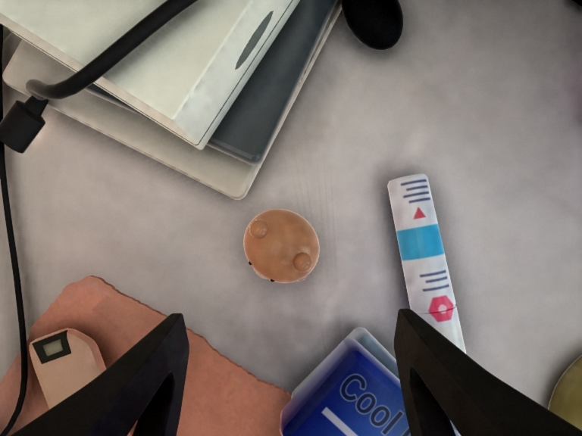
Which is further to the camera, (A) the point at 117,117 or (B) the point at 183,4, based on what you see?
(A) the point at 117,117

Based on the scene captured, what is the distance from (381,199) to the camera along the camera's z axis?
0.542 feet

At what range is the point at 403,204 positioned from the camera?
149 millimetres

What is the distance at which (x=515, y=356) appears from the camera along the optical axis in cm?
16.1

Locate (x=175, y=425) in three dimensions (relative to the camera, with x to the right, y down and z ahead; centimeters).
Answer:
(-2.9, 5.1, 10.0)

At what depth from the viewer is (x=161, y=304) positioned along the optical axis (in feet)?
0.534

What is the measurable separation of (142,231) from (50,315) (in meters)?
0.048

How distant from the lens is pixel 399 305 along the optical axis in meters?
0.162

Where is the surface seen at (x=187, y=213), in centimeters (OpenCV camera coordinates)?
(-4.2, -0.2, 16.5)

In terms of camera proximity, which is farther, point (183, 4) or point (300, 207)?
point (300, 207)

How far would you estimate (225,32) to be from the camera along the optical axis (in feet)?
0.379

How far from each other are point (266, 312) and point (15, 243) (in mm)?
106

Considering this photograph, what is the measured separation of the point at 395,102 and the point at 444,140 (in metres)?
0.025

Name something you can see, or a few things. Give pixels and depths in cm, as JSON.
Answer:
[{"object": "dark grey slab", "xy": [285, 74], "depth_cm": 15.2}, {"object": "white tube", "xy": [416, 197], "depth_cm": 14.7}]

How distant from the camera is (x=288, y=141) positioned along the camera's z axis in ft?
0.548

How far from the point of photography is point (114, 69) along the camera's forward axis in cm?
11.5

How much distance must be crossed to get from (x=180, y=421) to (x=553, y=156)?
18.4 centimetres
